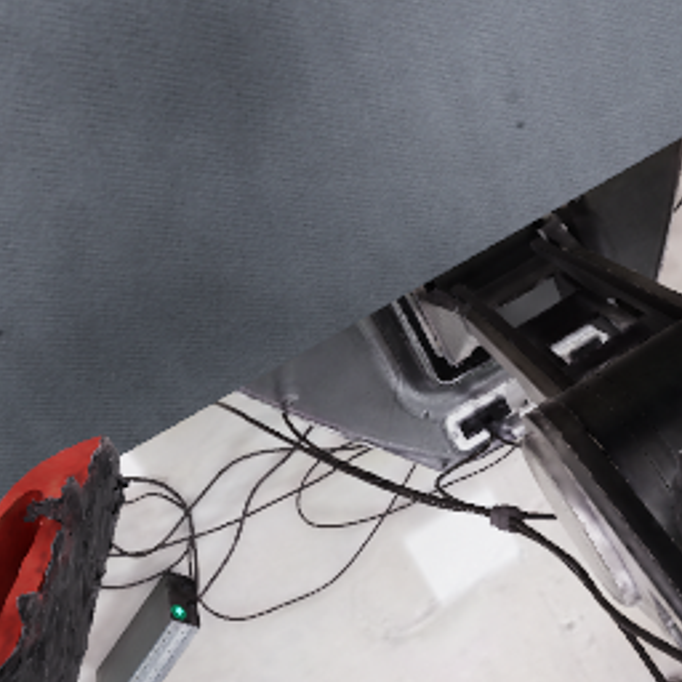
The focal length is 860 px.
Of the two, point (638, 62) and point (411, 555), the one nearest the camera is point (638, 62).
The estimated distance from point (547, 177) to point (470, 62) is 3 centimetres.
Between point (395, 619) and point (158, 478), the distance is 56 centimetres.
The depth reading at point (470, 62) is 16 centimetres.
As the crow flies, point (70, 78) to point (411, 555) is 149 centimetres.
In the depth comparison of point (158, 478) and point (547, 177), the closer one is point (547, 177).
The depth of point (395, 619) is 164 centimetres.
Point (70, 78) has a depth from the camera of 14 centimetres.
